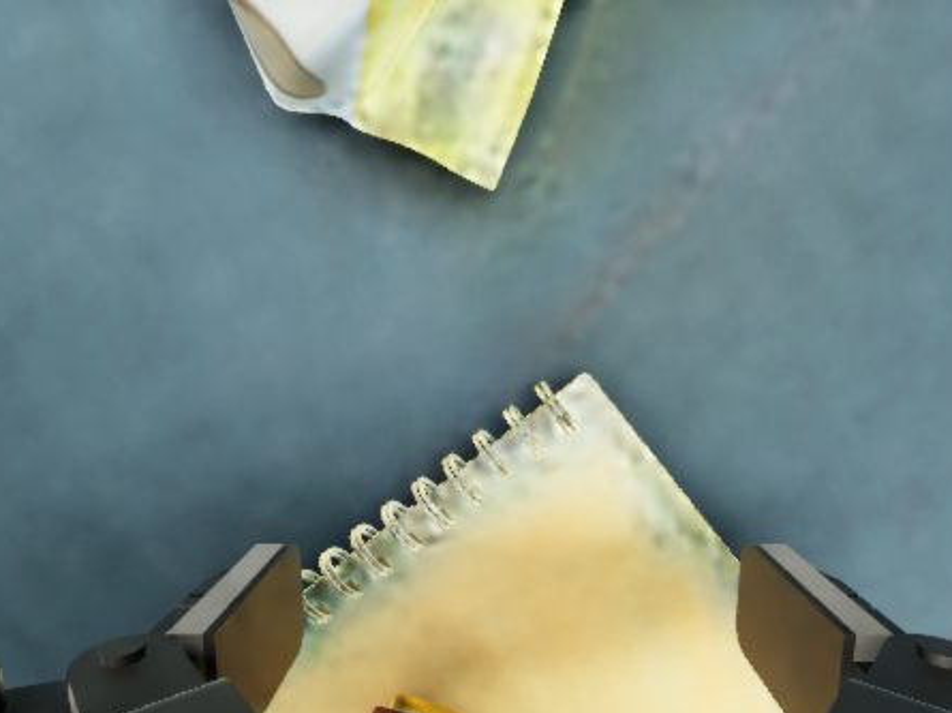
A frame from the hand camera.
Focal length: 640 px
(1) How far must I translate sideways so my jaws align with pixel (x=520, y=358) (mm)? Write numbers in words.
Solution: One millimetre to the right
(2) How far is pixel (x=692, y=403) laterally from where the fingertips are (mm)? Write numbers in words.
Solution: Forty-two millimetres to the right
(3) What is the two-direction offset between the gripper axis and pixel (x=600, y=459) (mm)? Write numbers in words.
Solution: Nineteen millimetres to the right and twenty millimetres up
